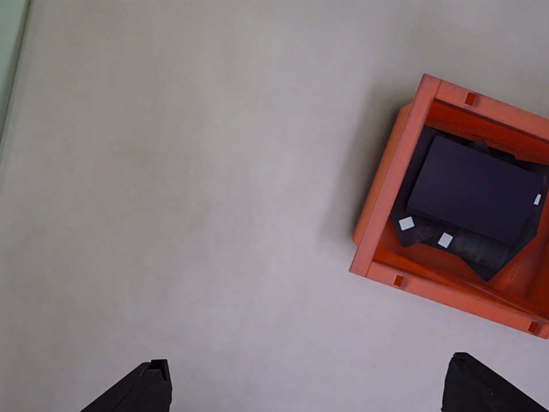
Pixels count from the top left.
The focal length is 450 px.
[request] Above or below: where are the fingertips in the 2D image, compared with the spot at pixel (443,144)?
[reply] below
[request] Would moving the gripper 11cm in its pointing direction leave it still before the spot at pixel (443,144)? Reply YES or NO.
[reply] YES
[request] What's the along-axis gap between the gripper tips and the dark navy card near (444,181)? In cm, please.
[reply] approx. 23.1cm
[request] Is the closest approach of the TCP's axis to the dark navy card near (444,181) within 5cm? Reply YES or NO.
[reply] NO
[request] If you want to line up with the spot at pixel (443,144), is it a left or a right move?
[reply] right
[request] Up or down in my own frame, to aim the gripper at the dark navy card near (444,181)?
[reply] down
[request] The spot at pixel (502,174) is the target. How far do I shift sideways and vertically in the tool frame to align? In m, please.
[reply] right: 0.145m and down: 0.045m
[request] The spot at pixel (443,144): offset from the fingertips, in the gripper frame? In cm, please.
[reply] right: 10.1cm, down: 2.5cm and forward: 23.9cm
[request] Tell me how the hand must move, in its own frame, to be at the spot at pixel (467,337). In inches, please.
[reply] right: 5.3in, down: 6.9in and forward: 8.2in
